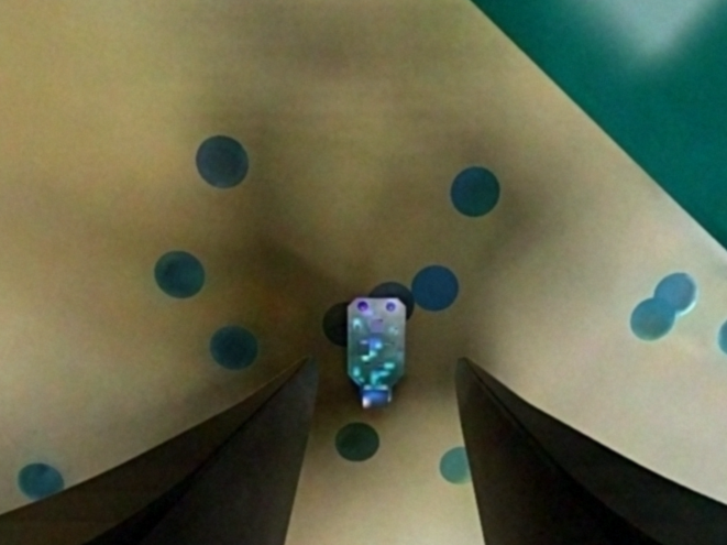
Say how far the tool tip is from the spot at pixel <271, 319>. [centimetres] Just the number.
4.7

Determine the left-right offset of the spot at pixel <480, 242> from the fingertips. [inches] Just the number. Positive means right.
1.3

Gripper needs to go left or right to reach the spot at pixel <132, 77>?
left

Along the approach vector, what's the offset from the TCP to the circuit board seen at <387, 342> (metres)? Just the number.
0.018

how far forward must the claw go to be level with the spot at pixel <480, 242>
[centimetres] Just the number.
3.8

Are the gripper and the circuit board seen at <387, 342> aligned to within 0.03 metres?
yes

